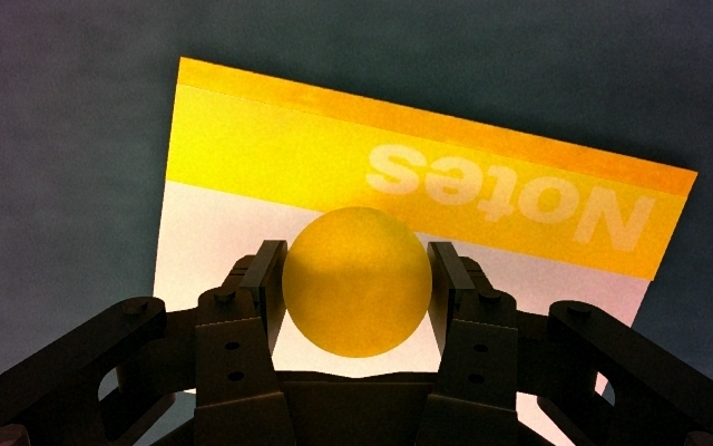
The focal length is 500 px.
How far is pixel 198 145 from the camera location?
0.195 meters

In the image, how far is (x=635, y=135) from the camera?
7.87 inches

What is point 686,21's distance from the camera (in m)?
0.187

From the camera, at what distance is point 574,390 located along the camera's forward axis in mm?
108

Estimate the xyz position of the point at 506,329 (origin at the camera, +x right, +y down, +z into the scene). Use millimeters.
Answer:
(28, 20, 91)

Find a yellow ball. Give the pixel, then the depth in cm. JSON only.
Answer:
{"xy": [374, 273], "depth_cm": 13.1}

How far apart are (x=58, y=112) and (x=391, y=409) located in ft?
0.607

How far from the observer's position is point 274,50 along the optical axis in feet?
0.622

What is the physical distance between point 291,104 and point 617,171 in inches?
5.19

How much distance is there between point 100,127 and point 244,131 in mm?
59

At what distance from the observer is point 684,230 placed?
8.36 inches

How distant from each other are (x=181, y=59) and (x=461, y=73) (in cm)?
10.6

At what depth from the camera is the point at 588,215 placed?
0.204 meters

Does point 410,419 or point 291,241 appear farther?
point 291,241

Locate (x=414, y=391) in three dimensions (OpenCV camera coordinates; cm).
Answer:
(1.0, 2.8, 8.3)

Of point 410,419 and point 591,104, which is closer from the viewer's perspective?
point 410,419

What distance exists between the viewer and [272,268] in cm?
13.3
